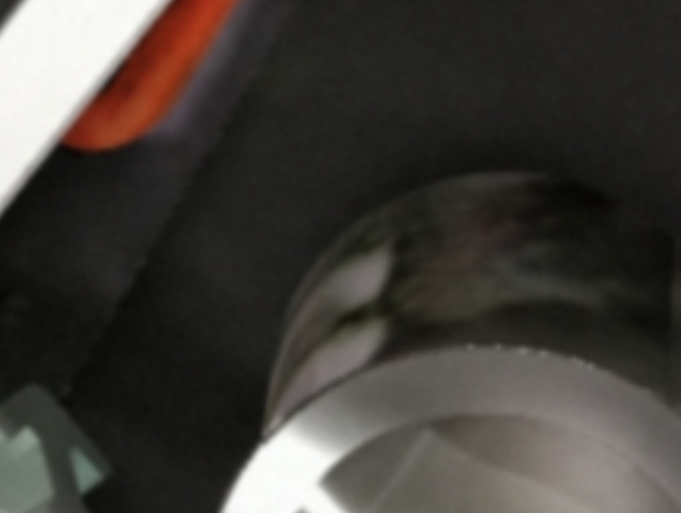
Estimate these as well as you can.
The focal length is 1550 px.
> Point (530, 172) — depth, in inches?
~8.1 inches
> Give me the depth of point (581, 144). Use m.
~0.203 meters
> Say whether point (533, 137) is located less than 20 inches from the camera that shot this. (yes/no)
yes
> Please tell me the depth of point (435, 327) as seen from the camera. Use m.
~0.155 meters
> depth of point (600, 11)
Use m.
~0.199 meters
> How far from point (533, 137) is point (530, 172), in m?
~0.005 meters
